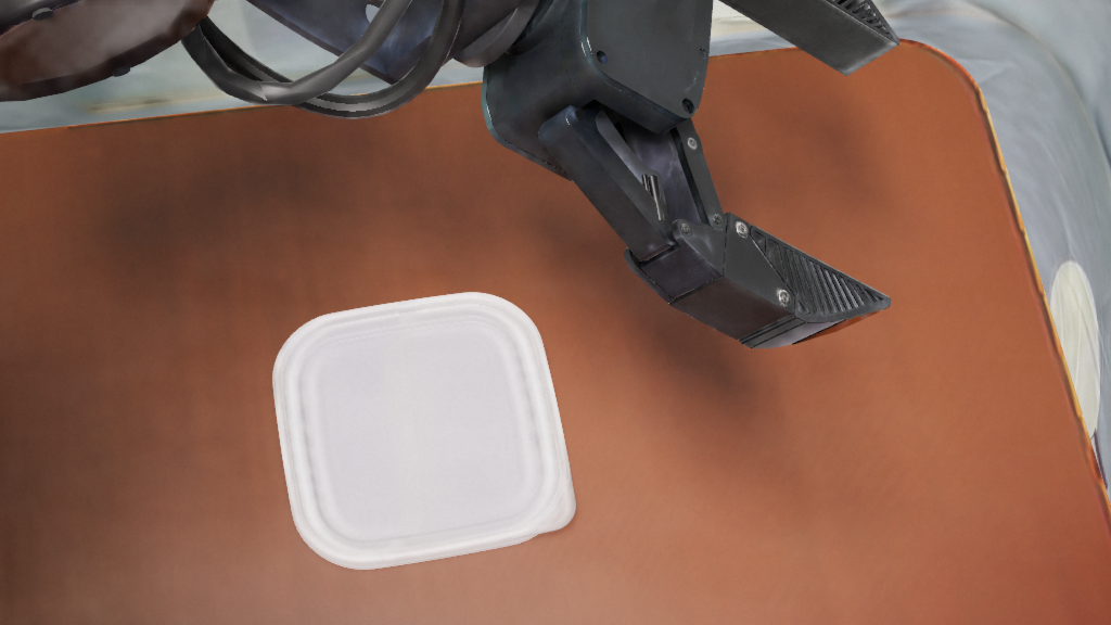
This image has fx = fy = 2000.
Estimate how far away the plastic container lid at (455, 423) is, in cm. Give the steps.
True size: about 11.6 cm
Edges: (282, 452), (557, 407)
Size in the image = sqrt((557 - 282)^2 + (452 - 407)^2) = 279 px
Depth = focal length * true size / size in the image = 2000 * 11.6 / 279 = 83.2 cm
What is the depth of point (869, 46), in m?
0.718
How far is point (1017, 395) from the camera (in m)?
0.863
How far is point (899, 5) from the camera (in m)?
1.024
